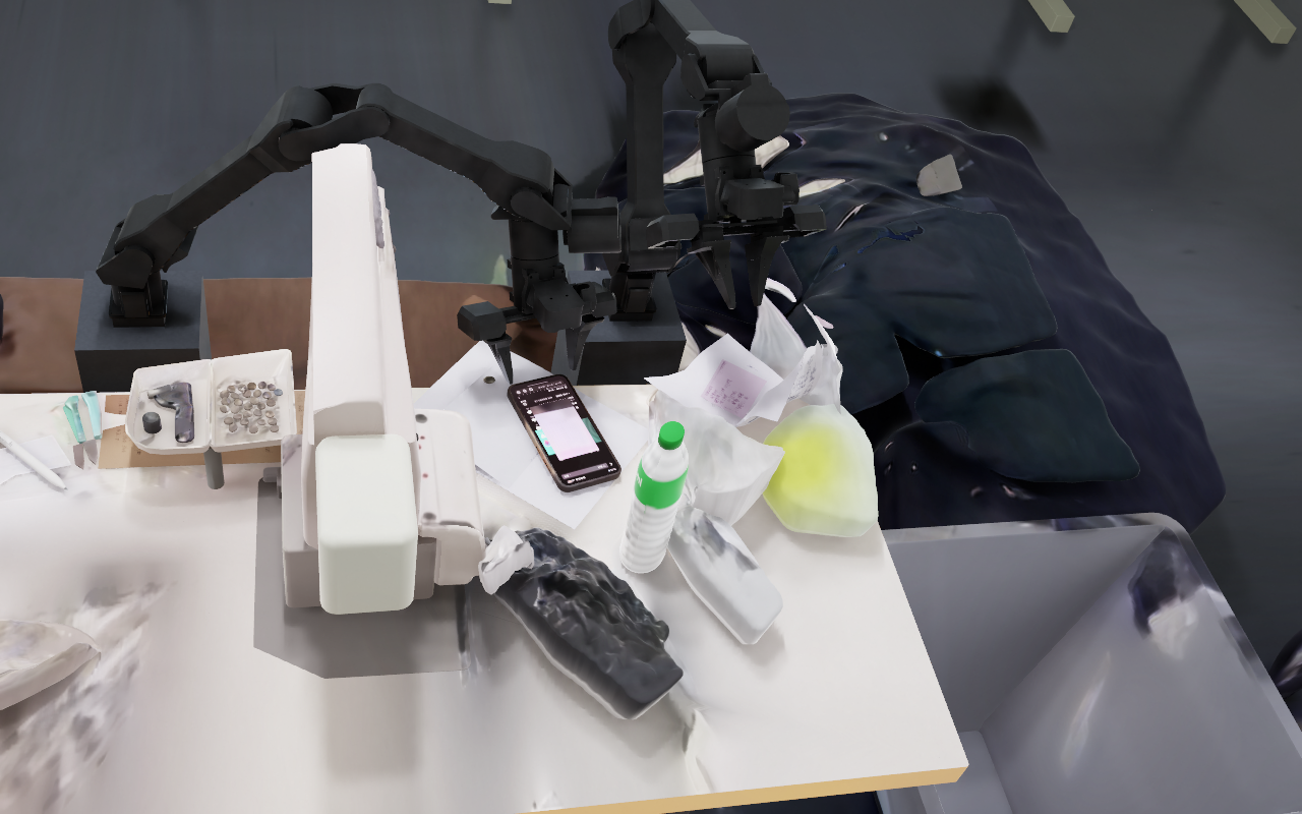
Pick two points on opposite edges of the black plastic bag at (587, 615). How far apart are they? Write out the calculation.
True size ≈ 12.1 cm
Edge pixels: (546, 657), (623, 580)
Size in pixels = √((623 − 546)² + (657 − 580)²) = 109 px
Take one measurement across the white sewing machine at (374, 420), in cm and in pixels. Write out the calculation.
True size ≈ 51.4 cm
Edge pixels: (367, 676), (381, 188)
Size in pixels = √((381 − 367)² + (676 − 188)²) = 488 px
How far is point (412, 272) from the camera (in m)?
2.785
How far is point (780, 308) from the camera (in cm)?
242.7
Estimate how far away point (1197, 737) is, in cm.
187.1
